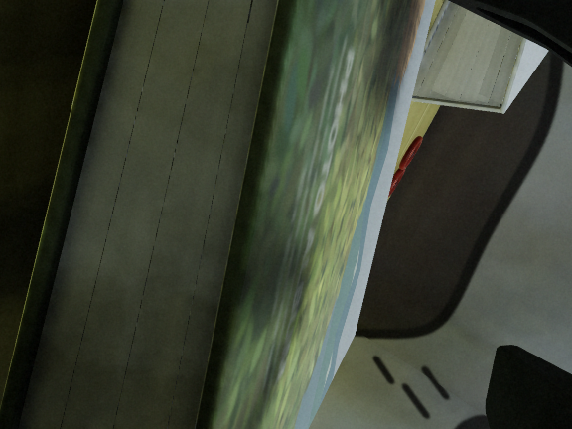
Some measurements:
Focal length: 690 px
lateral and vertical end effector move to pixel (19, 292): Left: 0.040 meters, up: 0.004 meters.
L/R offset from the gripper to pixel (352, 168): Right: 0.023 meters.
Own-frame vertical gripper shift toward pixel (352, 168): Up.
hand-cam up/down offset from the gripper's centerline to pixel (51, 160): Up: 0.032 meters.
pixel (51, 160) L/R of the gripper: Left.
